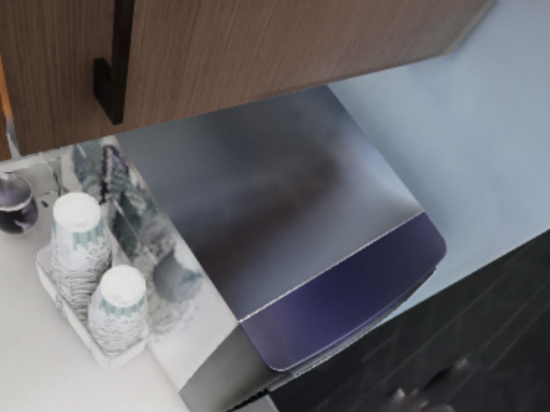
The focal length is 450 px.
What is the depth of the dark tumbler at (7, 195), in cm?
82.6
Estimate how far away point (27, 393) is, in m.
0.792
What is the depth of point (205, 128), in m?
0.626
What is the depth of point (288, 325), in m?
0.549
